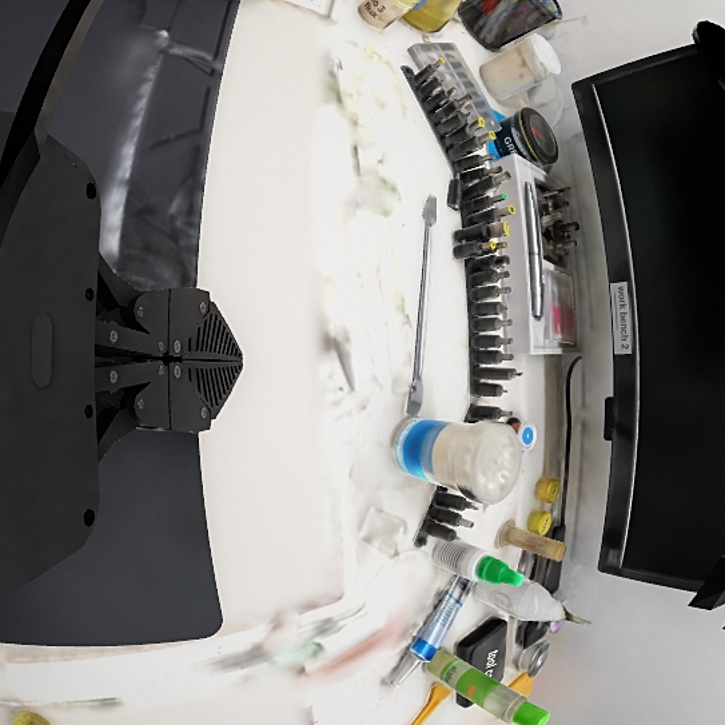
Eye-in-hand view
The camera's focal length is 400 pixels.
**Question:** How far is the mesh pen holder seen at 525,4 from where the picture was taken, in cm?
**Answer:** Around 29.2 centimeters

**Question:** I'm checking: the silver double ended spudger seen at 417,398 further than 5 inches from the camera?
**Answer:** Yes

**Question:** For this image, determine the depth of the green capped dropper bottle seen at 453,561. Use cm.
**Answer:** Around 28.4 centimeters

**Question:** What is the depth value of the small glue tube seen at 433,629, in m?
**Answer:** Around 0.289 meters

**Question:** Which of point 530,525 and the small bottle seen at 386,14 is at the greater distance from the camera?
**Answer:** Point 530,525

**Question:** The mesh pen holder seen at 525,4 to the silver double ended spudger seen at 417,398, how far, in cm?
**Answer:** Around 44.6 centimeters

